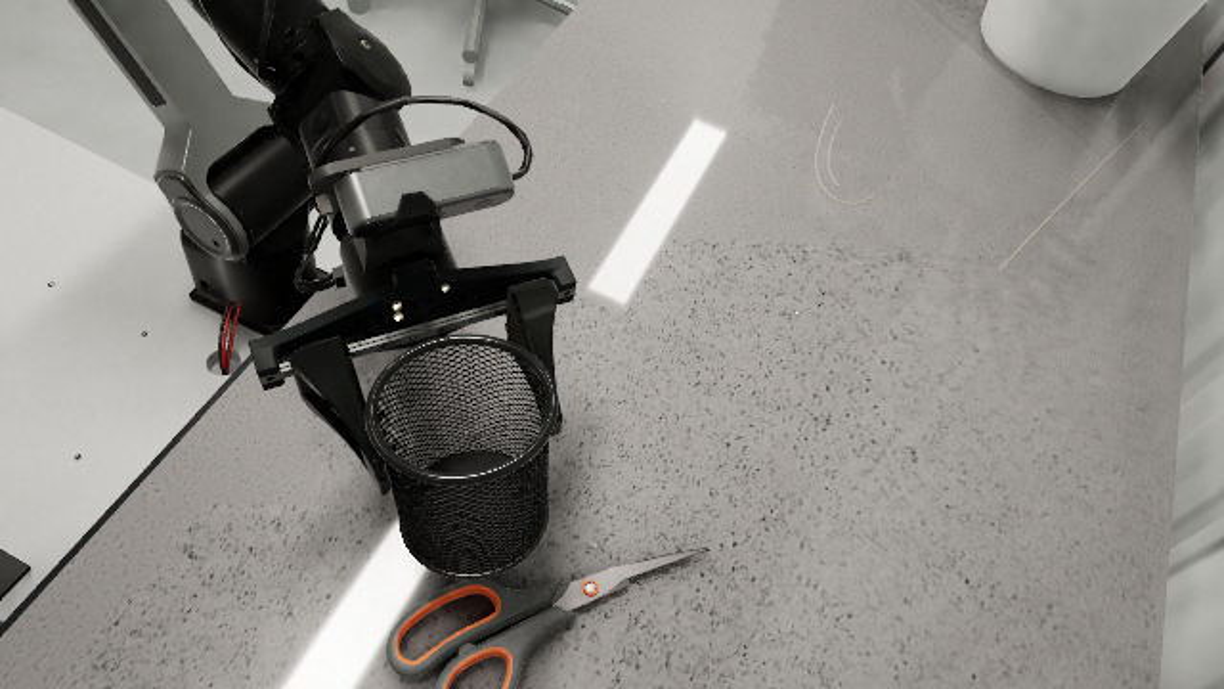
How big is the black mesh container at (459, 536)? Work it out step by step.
Physical size ≈ 12.8 cm
Opposite edges: (461, 335), (461, 579)
Size in pixels = 579 - 335 = 244 px
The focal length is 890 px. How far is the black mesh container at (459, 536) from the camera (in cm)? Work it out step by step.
Depth = focal length × physical size / size in pixels = 890 × 12.8 / 244 = 46.7 cm
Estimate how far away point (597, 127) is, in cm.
78.8
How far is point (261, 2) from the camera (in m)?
0.477
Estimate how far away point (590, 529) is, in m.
0.560
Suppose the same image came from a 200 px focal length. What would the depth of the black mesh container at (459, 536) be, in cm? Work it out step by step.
Depth = focal length × physical size / size in pixels = 200 × 12.8 / 244 = 10.5 cm
